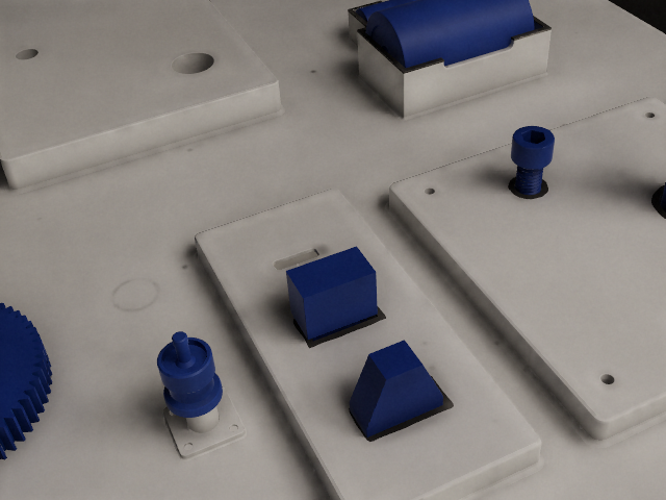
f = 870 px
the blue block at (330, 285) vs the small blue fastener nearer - The blue block
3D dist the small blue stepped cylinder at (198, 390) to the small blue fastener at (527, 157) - 13 centimeters
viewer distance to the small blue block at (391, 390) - 21 centimeters
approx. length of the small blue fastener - 2 centimeters
